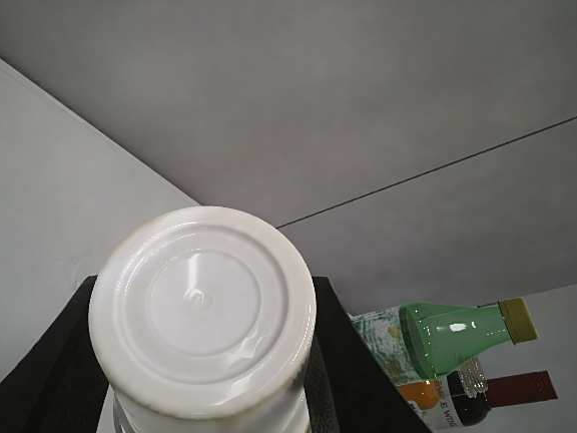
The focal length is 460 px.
[INFO] the green plastic soda bottle at column 414, row 355 distance along gripper axis: 12.8cm
[INFO] the green plastic soda bottle at column 414, row 355 sideways distance from gripper: 14.2cm to the right
